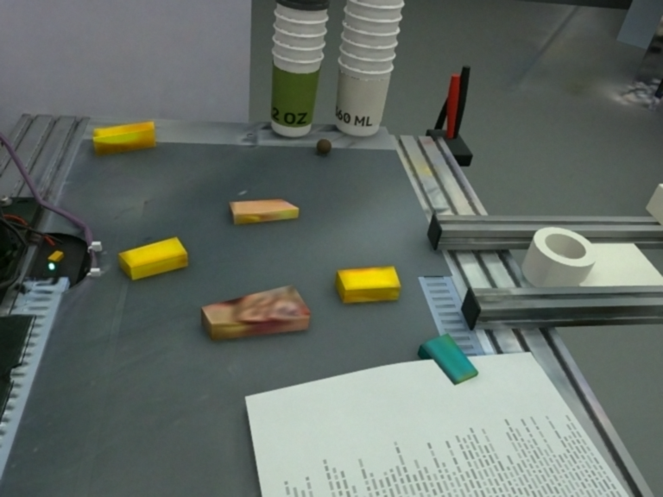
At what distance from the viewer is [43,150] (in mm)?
729

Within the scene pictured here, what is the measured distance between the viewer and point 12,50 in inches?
29.34

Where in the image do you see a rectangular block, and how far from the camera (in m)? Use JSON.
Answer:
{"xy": [259, 320], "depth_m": 0.516}

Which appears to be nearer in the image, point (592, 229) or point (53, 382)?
point (53, 382)

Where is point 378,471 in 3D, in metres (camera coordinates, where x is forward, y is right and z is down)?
(0.416, 0.034, 0.163)

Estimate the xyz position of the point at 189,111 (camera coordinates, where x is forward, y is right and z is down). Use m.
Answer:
(0.830, -0.207, -0.199)

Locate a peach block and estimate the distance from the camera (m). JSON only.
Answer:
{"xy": [268, 206], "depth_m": 0.668}

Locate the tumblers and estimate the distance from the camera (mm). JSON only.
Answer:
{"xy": [287, 89], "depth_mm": 787}

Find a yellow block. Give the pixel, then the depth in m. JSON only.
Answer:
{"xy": [131, 133], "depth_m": 0.739}

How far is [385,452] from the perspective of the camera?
42.9cm

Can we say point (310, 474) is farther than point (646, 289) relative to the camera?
No

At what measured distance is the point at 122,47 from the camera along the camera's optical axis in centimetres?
76.0

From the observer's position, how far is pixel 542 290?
57.5 centimetres

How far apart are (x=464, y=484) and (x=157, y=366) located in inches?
10.47

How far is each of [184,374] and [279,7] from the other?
0.492 m

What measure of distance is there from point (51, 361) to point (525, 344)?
1.439 ft

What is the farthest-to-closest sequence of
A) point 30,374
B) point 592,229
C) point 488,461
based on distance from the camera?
point 592,229
point 30,374
point 488,461

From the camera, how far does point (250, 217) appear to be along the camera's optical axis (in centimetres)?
65.7

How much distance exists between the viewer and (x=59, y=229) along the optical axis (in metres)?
0.612

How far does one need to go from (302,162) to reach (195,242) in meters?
0.224

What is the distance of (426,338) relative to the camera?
551 mm

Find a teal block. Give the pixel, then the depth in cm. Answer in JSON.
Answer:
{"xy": [449, 364], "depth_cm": 51.0}
